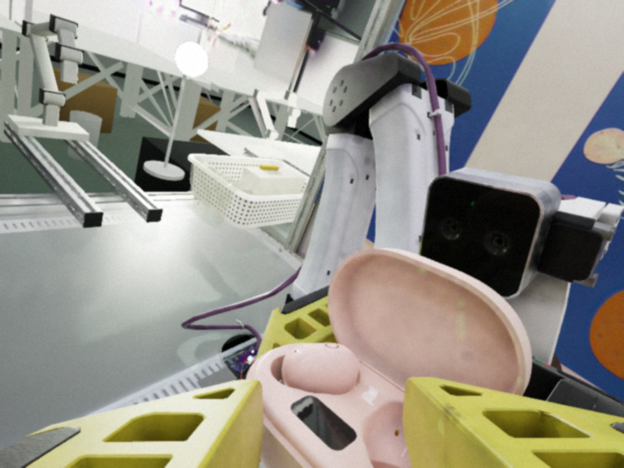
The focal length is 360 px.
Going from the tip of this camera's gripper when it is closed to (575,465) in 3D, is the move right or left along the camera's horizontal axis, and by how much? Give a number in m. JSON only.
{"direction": "right", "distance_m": 0.027}

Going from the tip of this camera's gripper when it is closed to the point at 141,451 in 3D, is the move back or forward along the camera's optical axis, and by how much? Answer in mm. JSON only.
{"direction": "back", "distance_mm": 38}

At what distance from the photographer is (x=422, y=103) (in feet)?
1.003

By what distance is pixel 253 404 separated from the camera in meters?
0.068

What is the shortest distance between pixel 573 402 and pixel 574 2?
62.3 cm

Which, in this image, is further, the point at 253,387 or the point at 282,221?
the point at 282,221

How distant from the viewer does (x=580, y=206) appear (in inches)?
5.57

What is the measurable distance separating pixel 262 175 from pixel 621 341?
2.574 feet

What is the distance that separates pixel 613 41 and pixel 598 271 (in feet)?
1.047

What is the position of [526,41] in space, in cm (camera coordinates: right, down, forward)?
(32.6, -29.2, 54.7)

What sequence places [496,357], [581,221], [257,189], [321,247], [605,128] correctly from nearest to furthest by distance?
1. [496,357]
2. [581,221]
3. [321,247]
4. [605,128]
5. [257,189]

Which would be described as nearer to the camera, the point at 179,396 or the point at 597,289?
the point at 179,396

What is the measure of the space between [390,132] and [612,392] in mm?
538

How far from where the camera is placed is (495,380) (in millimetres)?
93

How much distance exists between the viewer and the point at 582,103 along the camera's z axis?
0.516 metres

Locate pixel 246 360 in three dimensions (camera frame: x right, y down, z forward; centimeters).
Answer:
(-9.2, 17.7, 50.6)

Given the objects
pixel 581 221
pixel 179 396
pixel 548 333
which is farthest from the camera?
pixel 548 333

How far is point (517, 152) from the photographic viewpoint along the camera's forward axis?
57.0 cm

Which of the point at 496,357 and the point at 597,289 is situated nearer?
the point at 496,357

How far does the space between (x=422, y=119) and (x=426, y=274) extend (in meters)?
0.233

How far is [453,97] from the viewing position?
12.77 inches

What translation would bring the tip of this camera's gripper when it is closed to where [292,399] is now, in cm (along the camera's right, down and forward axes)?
(-0.9, 0.5, 0.8)

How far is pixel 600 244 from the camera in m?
0.120

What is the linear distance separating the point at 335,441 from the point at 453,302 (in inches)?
1.91

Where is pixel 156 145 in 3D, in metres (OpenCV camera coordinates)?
(-0.671, -0.384, 1.554)

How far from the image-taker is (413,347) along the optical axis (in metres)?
0.111

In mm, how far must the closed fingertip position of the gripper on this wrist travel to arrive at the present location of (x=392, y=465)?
25
